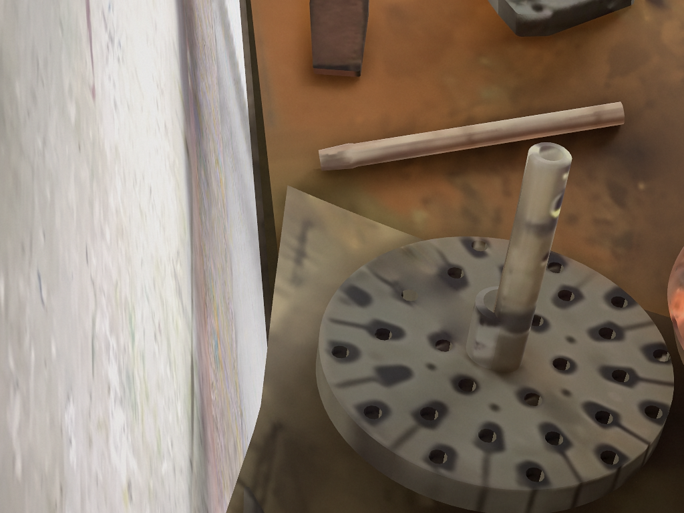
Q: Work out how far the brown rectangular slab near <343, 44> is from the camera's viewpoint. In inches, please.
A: 29.4in
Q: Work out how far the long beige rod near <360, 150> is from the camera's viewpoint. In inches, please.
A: 27.7in
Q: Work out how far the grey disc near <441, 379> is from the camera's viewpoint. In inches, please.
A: 23.5in
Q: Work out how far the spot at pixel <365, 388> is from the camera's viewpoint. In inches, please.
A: 23.2in
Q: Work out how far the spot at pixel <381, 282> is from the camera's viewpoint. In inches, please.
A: 25.0in
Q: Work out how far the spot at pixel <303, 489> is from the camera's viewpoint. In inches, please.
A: 24.0in
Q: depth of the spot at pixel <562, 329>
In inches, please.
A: 24.5in
